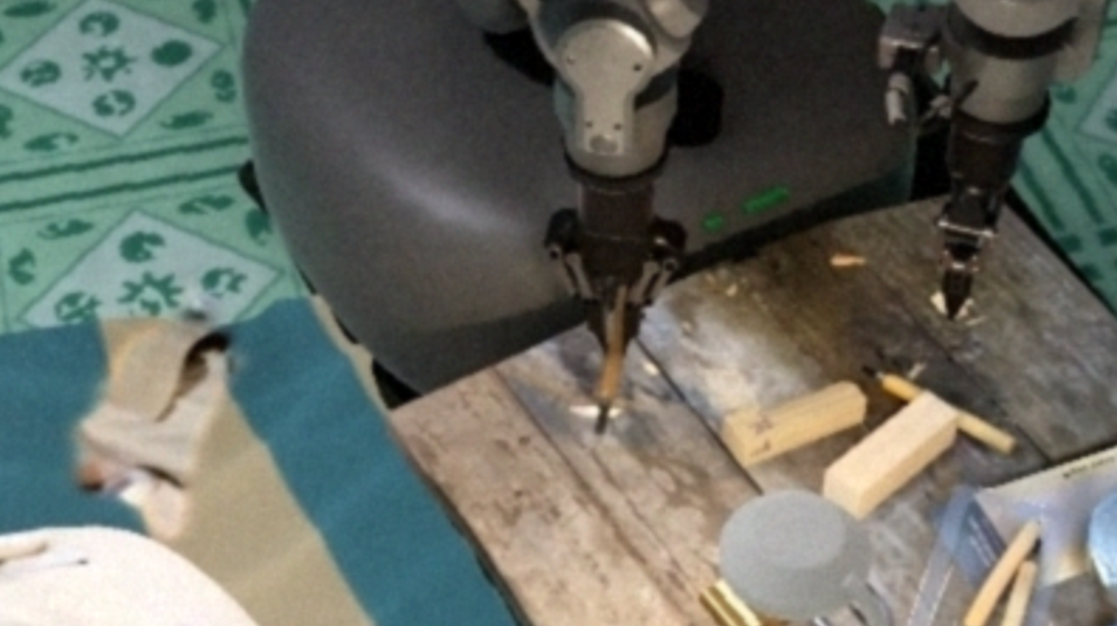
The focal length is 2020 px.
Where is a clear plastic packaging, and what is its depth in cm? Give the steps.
Position in the image: (966, 548)
Edge pixels: (928, 568), (1049, 604)
Apparent size = √((1049 - 928)² + (604 - 568)²) = 126 px
True size ≈ 8.3 cm
Depth = focal length · true size / apparent size = 2020 · 8.3 / 126 = 133.1 cm
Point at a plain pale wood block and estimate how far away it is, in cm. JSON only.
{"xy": [861, 483], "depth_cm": 138.3}
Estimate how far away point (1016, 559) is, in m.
1.36
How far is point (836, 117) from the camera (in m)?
1.69
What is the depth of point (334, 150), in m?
1.66
